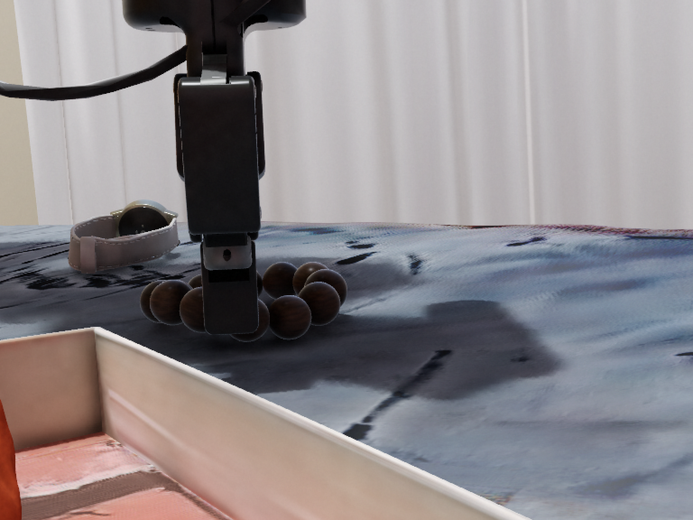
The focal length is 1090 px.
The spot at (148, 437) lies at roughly 31.7 centimeters from the camera.
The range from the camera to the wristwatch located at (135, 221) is 72.7 centimeters.
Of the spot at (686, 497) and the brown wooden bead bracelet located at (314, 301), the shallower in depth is the spot at (686, 497).
